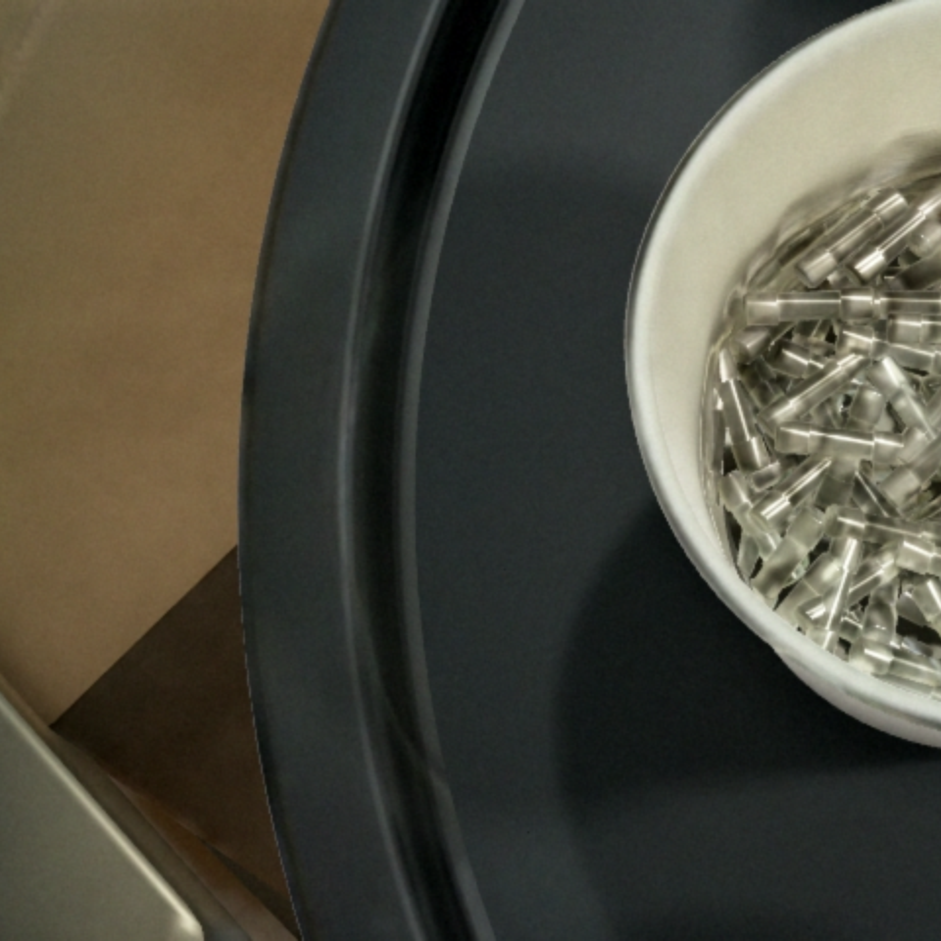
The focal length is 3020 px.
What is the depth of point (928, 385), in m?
0.47
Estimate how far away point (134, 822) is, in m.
0.79
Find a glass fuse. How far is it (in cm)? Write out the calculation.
Pixel: (877, 206)
Edges: (800, 279), (901, 194)
Size in the image = √((901 − 800)² + (279 − 194)²) = 132 px
True size ≈ 2.0 cm
Depth = focal length × true size / size in the image = 3020 × 2.0 / 132 = 45.8 cm
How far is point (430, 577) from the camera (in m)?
0.50
